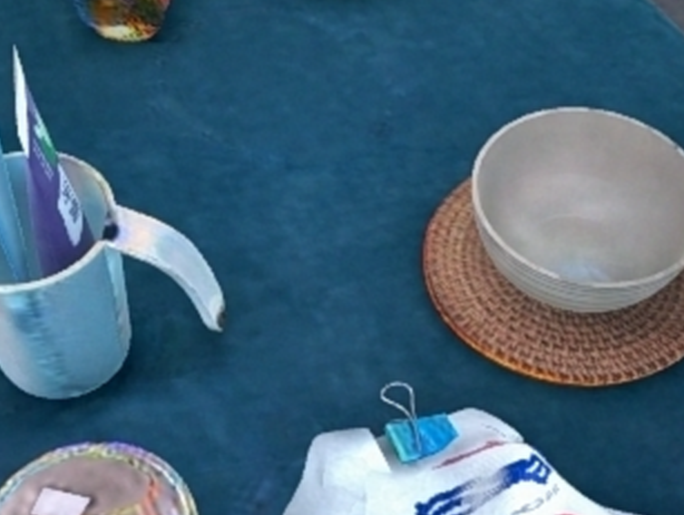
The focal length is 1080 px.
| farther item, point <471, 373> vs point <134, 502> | Point <471, 373> |
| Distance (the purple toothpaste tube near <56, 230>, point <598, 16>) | 40.9 cm |
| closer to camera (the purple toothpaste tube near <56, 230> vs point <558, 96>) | The purple toothpaste tube near <56, 230> |
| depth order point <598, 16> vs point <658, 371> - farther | Point <598, 16> |
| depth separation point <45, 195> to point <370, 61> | 24.0 cm |
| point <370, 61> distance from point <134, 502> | 35.2 cm |
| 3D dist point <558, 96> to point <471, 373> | 21.0 cm |
